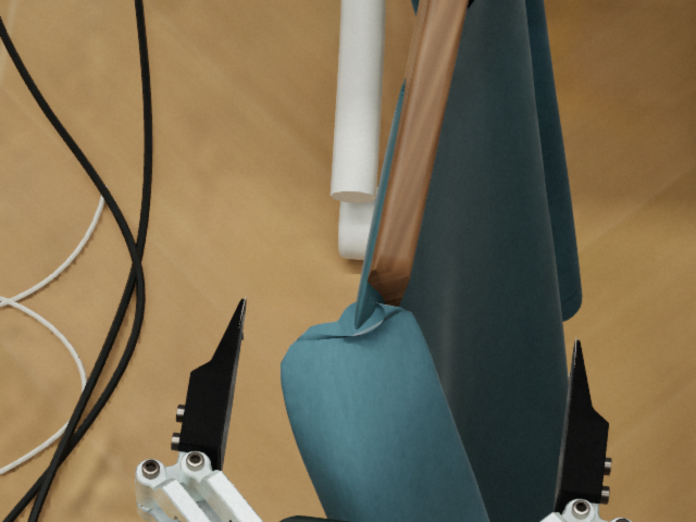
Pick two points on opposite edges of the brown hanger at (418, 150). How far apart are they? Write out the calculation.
Physical size ≈ 1.3 cm
Opposite edges: (394, 145), (435, 154)
Size in the image = sqrt((435 - 394)^2 + (154 - 145)^2) = 42 px
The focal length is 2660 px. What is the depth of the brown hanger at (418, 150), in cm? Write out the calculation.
Distance = focal length * physical size / size in the image = 2660 * 1.3 / 42 = 82.3 cm
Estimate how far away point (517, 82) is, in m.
0.96
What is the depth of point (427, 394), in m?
0.83
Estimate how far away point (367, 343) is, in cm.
81.6
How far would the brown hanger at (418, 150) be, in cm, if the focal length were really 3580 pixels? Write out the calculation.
Distance = focal length * physical size / size in the image = 3580 * 1.3 / 42 = 110.8 cm
